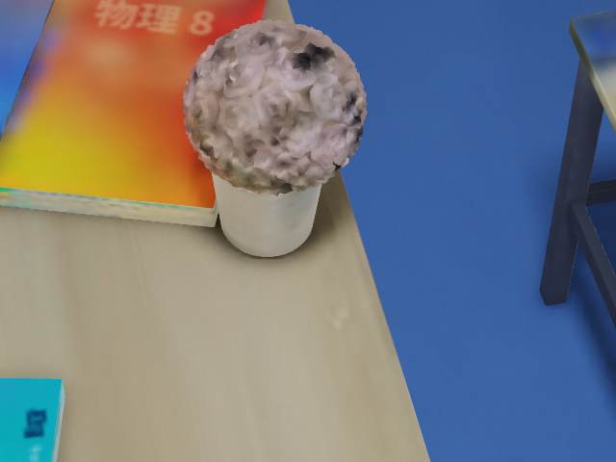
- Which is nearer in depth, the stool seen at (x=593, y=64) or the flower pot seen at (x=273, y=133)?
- When the stool seen at (x=593, y=64) and the flower pot seen at (x=273, y=133) are compared by distance to the camera, the closer is the flower pot.
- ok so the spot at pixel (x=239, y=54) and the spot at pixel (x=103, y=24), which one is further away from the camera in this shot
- Comparing the spot at pixel (x=103, y=24) and the spot at pixel (x=239, y=54), the more distant object is the spot at pixel (x=103, y=24).
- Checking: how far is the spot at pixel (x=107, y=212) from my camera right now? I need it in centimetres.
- Along the camera's viewing axis, the spot at pixel (x=107, y=212) is 134 cm out.
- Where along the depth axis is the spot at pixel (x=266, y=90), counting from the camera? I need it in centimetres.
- Measured from the camera, the spot at pixel (x=266, y=90) is 120 cm away.
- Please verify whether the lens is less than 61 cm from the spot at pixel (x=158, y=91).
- no
